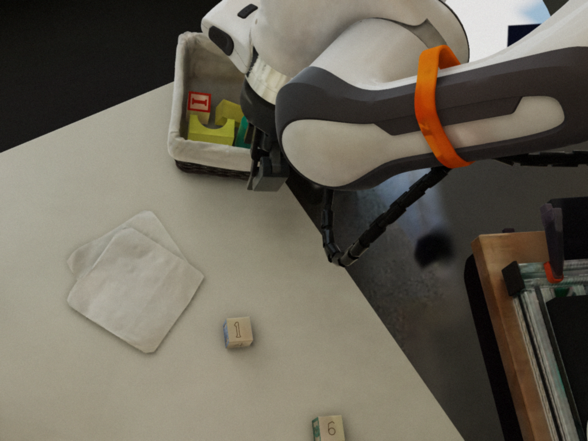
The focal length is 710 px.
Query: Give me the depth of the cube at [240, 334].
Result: 0.850 m
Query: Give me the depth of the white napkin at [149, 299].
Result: 0.868 m
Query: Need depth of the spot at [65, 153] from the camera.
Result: 0.929 m
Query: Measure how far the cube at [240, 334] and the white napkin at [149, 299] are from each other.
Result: 0.121 m
